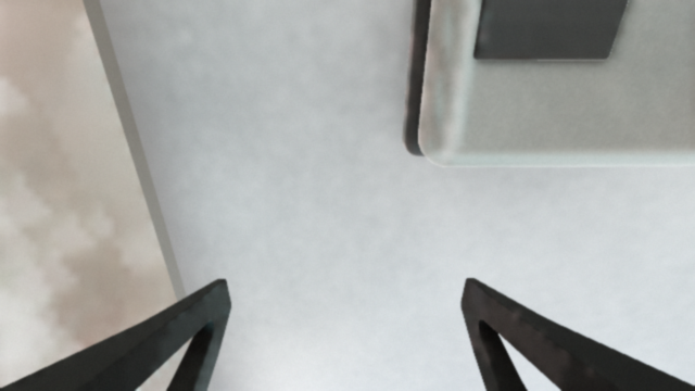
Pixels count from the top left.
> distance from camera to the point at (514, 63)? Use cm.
32.8
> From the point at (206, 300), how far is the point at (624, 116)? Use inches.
18.9
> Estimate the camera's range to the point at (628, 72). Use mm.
333
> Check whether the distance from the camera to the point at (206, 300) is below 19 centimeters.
yes
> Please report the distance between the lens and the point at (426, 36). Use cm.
39.3
